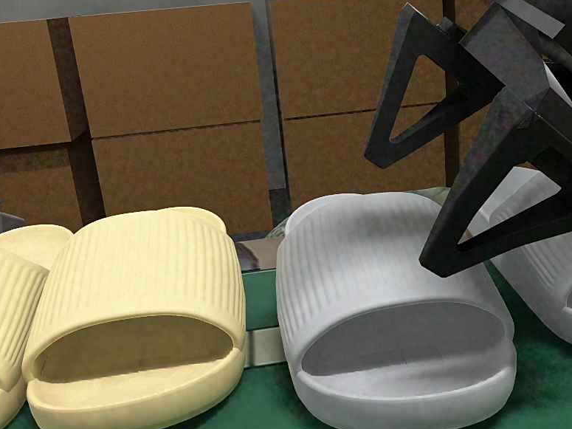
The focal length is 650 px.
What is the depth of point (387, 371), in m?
0.304
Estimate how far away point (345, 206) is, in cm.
33.6
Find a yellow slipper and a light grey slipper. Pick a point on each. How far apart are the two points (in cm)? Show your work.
Yellow slipper: at (111, 314), depth ≈ 30.2 cm
Light grey slipper: at (407, 350), depth ≈ 32.0 cm
Difference in the image plane ≈ 14.0 cm
Depth difference = 32.0 - 30.2 = 1.8 cm
Distance = √(difference in the image plane² + depth difference²) = √(14.0² + 1.8²) = 14.1 cm
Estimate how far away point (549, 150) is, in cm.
23.1
